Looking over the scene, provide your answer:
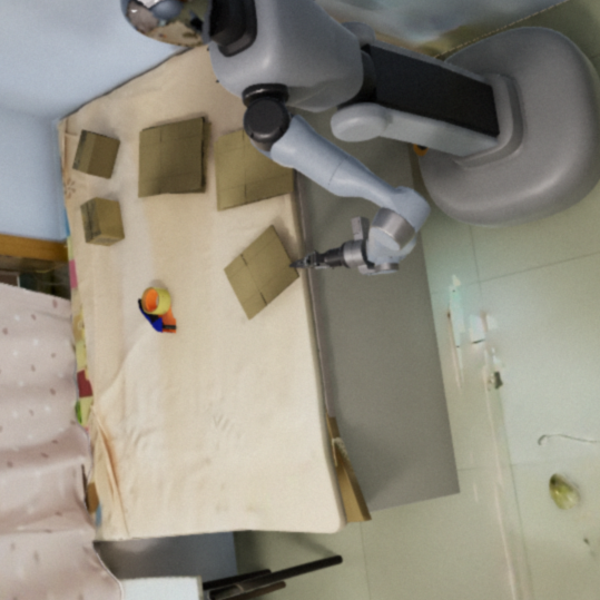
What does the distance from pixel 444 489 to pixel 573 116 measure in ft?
3.974

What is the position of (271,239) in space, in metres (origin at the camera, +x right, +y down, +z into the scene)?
(-0.079, -0.164, 2.424)

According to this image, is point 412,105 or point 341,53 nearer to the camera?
point 341,53

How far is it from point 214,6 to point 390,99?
601 mm

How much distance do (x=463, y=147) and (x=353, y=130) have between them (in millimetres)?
465

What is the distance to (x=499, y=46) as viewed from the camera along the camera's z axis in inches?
104.57

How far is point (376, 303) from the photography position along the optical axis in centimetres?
274.4

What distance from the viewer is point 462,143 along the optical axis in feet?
8.176

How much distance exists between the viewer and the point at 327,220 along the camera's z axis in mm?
2624

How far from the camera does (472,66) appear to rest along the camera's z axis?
2.701 m

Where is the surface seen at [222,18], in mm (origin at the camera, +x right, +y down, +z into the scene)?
(-159, -575, 1822)

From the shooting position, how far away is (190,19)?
1739 mm

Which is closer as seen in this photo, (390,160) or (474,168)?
(474,168)

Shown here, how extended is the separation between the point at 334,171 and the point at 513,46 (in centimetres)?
107.9

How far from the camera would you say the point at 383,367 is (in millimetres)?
2695

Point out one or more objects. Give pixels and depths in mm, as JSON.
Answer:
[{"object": "flat cardboard blank", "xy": [265, 253], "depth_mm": 2434}]

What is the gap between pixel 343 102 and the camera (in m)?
2.219
